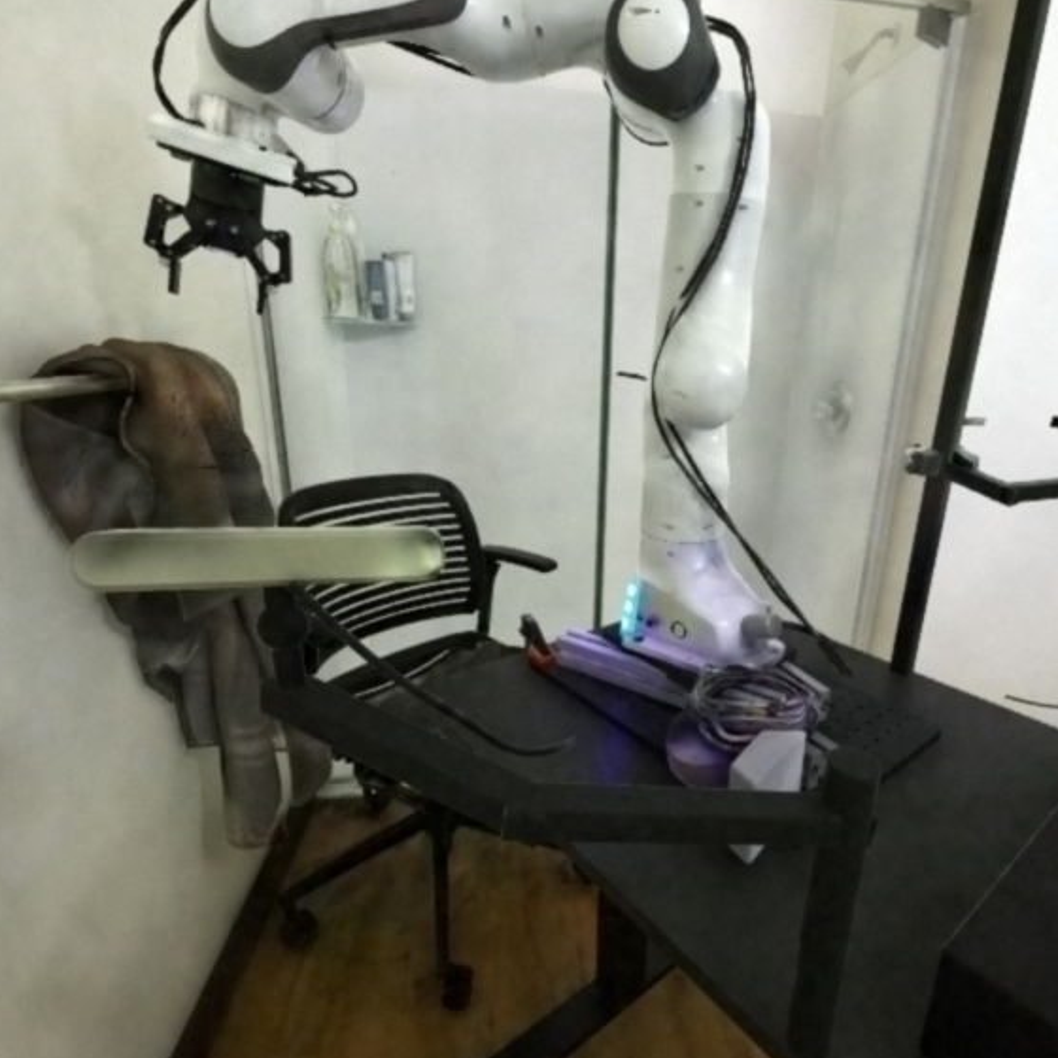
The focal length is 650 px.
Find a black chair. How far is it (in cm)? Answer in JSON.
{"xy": [477, 563], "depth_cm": 151.8}
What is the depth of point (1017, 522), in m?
1.649
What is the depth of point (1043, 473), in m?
1.617
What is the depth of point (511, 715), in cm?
80.0
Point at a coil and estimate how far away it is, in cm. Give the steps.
Location: (707, 682)
Edges: (691, 689), (812, 735)
Apparent span = sqrt((812 - 691)^2 + (735 - 689)^2) = 129 px
Real span: about 13.2 cm
Distance = focal length * real span / apparent span = 650 * 13.2 / 129 = 66.5 cm
